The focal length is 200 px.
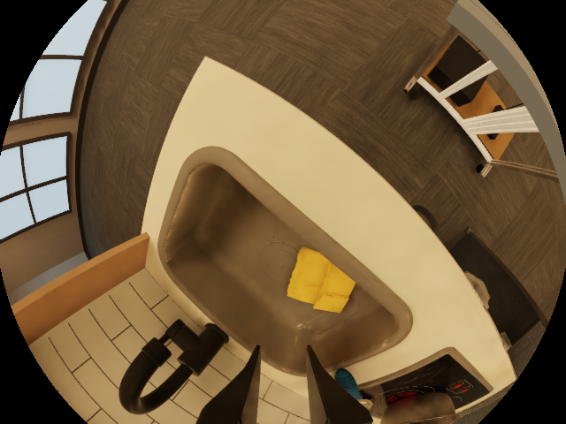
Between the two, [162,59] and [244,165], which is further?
[162,59]

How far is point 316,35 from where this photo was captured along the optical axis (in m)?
0.596

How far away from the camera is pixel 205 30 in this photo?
2.380 ft

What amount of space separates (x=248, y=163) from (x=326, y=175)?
5.3cm

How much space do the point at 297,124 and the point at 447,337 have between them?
220 mm

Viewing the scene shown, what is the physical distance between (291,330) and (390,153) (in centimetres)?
69.9

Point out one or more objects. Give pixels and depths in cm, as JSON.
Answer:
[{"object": "tap lever", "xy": [177, 327], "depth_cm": 17.7}]

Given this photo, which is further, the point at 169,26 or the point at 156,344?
the point at 169,26

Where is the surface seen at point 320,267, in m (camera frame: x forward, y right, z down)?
(0.204, 0.040, 0.059)

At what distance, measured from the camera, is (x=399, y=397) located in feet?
0.484

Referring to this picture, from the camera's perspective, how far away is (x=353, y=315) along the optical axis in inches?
8.24

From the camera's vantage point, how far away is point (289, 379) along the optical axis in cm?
20.2

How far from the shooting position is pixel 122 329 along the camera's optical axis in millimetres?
155

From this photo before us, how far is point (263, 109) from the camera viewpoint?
0.375 feet

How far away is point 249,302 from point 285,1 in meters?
1.168

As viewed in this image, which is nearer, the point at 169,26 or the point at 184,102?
the point at 184,102

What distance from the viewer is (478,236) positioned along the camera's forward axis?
585 millimetres

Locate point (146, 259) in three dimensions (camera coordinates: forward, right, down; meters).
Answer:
(0.226, -0.191, 0.066)
